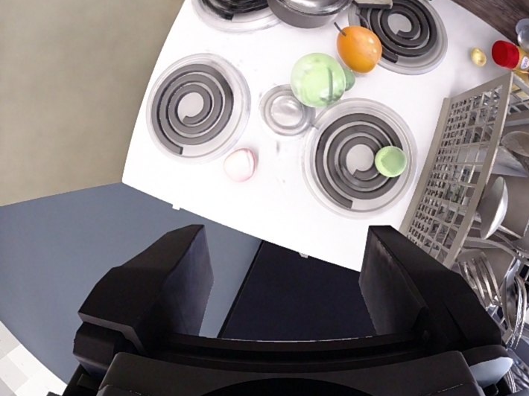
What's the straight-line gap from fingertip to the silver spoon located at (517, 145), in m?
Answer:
approximately 0.162 metres
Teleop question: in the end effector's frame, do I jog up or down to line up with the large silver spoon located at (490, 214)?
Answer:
down
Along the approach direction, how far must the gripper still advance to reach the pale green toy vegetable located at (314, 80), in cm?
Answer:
approximately 15.7 centimetres
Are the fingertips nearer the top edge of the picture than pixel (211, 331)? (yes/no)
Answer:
yes
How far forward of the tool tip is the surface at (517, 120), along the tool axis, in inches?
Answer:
approximately 4.8 inches
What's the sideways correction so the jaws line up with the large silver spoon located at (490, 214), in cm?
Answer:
right by 13.9 centimetres
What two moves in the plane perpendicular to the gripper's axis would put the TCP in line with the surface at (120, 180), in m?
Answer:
left by 0.209 metres and down by 0.035 metres
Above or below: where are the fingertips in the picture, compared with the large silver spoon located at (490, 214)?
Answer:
below
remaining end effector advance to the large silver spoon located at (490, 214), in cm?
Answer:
approximately 5.3 centimetres
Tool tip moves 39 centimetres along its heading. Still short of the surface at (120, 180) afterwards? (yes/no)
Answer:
no
